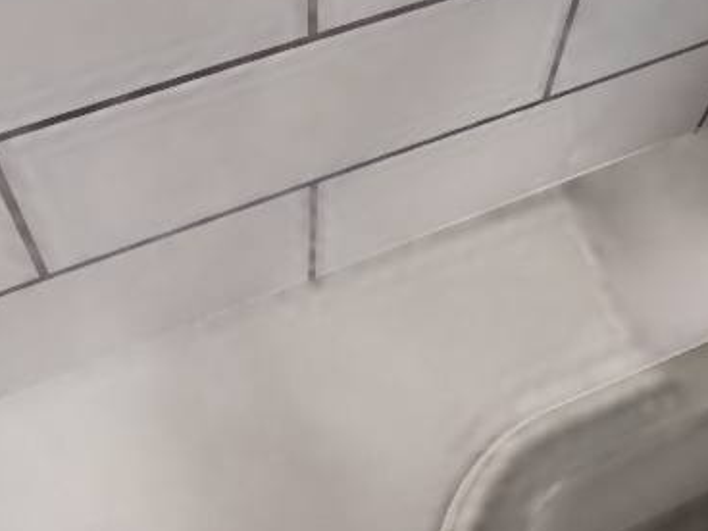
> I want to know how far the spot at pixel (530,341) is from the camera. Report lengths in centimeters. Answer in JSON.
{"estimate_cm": 21.1}
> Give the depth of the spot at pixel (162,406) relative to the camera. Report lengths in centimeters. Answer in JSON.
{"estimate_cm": 20.0}
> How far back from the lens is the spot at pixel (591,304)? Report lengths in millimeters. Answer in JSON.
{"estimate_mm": 216}
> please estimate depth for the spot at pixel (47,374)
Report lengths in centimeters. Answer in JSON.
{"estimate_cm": 19.9}
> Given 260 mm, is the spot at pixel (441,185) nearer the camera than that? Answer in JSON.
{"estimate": true}
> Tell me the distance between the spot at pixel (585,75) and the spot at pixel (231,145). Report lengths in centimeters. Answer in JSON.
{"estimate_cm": 7.3}
